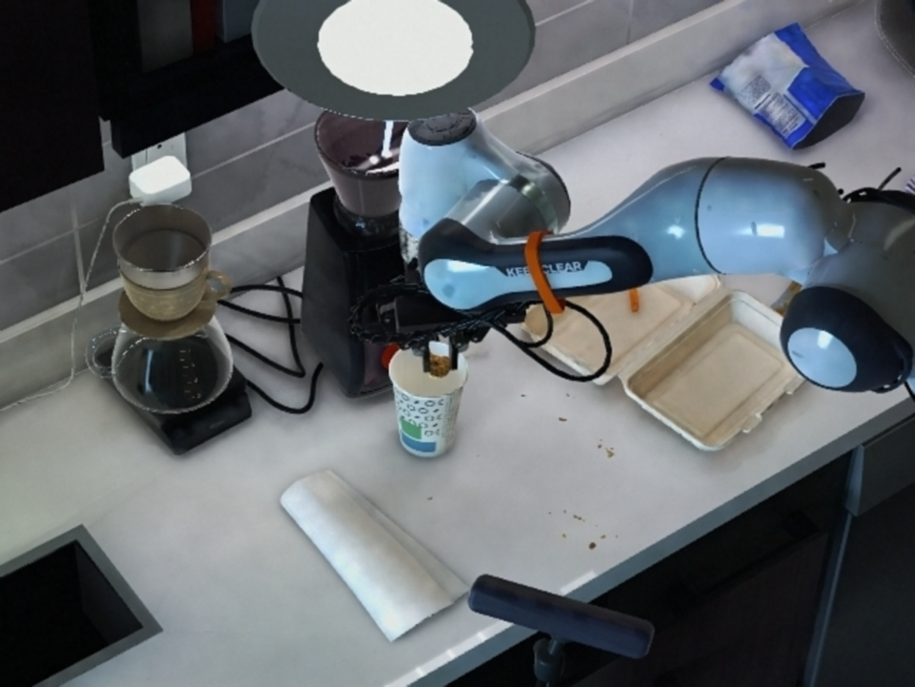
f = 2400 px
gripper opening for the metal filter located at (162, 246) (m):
0.11
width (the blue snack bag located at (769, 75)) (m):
0.17
